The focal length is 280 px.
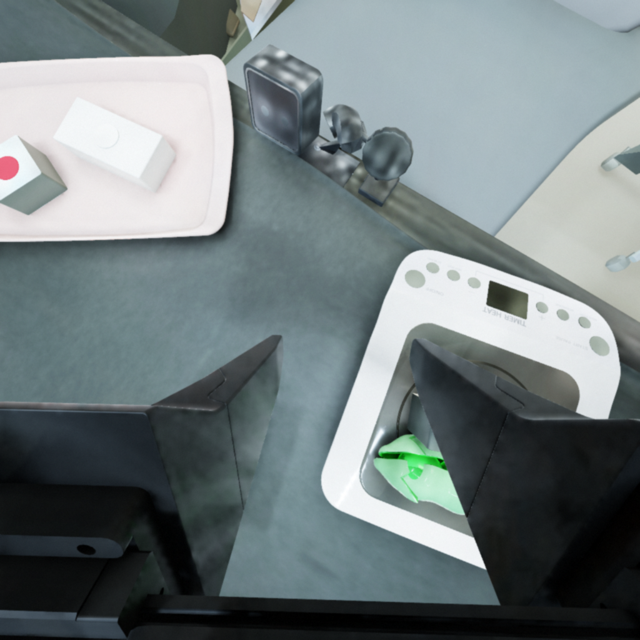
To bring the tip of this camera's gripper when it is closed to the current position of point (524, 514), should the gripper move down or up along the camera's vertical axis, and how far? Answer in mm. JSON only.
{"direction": "down", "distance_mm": 28}

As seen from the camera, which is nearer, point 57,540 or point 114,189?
point 57,540

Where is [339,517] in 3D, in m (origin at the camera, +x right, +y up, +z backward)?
(0.014, -0.143, -0.204)

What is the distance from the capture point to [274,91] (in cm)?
18.4

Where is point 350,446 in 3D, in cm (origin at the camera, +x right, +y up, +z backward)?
(1.9, -7.8, -17.4)

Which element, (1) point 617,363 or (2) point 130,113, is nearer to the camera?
(1) point 617,363

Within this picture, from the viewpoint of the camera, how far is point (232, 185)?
0.226m

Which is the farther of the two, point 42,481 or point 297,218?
point 297,218

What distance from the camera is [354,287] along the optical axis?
21.8 cm

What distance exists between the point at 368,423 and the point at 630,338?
215 mm

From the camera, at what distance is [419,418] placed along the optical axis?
0.512ft

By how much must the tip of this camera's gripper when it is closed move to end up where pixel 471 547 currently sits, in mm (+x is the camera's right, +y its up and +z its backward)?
(80, -124, -56)

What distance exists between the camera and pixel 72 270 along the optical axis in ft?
0.727

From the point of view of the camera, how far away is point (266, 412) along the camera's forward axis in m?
0.090

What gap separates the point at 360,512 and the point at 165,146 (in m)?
0.287

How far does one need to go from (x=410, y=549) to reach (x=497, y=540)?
0.180 meters

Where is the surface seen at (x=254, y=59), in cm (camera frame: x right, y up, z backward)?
(-4.2, 16.5, -17.9)

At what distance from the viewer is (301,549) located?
20.2cm

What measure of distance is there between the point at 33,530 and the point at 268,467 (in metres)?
0.188

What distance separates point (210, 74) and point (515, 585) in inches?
12.61

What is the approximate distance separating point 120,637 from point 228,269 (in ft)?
0.677

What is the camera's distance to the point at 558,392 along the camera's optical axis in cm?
17.6

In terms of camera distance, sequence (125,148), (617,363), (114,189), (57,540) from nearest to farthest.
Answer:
(57,540), (617,363), (125,148), (114,189)

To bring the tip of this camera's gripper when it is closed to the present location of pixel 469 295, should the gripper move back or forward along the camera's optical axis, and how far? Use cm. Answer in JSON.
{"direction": "forward", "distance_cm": 7.3}

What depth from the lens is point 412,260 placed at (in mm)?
192

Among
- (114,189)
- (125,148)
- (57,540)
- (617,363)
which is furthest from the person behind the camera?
(114,189)

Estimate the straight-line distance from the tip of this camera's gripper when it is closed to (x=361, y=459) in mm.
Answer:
97
